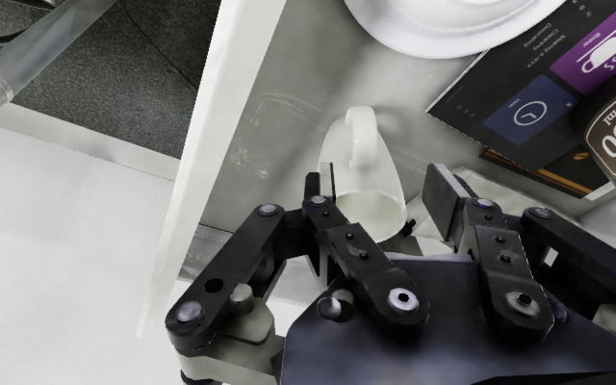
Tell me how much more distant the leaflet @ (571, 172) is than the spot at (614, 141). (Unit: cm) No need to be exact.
Depth difference is 10 centimeters.
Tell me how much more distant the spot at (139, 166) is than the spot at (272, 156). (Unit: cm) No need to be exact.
Depth difference is 86 centimeters.
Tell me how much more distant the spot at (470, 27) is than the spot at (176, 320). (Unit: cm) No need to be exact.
Depth difference is 12 centimeters.
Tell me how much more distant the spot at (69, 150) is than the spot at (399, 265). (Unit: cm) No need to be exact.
Depth difference is 102 centimeters.
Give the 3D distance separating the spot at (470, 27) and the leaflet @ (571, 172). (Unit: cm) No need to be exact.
Best guess: 24 centimeters.
